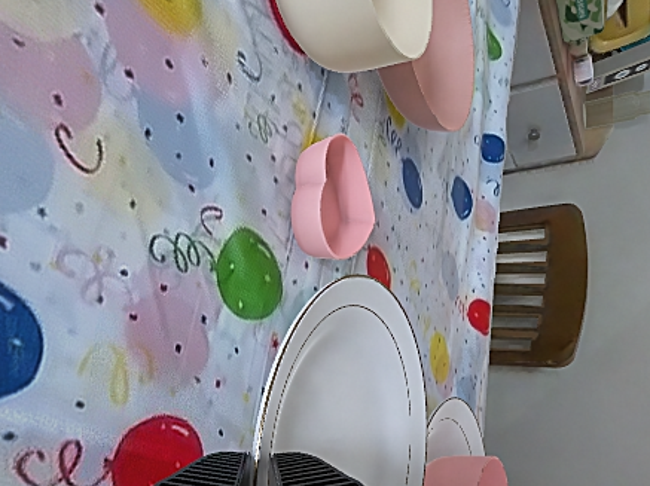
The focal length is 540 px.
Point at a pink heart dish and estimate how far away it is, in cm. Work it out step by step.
Pixel: (327, 164)
Endpoints: (333, 135), (333, 259)
Size in pixels = 259 − 135 = 124 px
Actual size ≈ 7.1 cm
Distance = focal length × actual size ÷ size in pixels = 540 × 7.1 ÷ 124 = 30.9 cm
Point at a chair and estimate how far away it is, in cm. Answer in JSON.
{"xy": [567, 251], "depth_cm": 116.0}
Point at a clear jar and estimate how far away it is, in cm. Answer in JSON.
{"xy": [643, 104], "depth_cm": 115.7}
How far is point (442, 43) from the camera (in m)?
0.48
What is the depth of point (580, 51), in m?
1.04
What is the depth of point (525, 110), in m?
1.12
